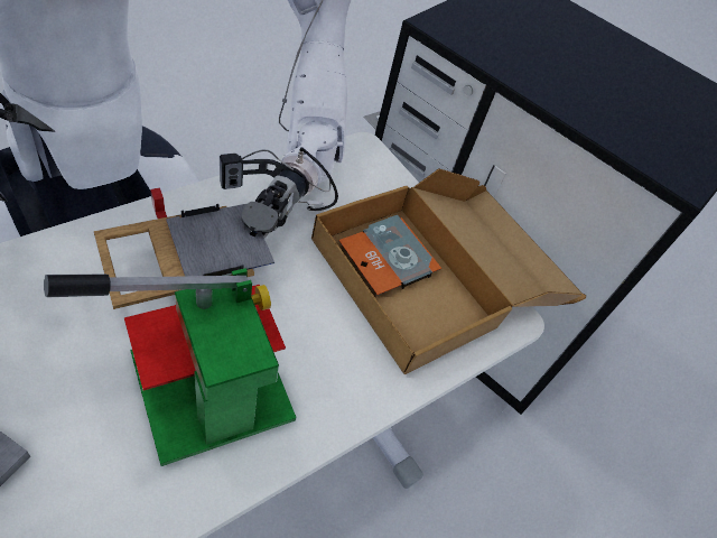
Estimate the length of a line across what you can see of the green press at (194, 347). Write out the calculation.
Physical span ≈ 40.4 cm
Endpoints: (112, 227), (253, 434)
Apparent span = √((253 − 112)² + (434 − 227)²) = 250 px
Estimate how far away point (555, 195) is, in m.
1.295
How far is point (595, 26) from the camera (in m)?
1.455
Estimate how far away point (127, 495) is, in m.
0.828
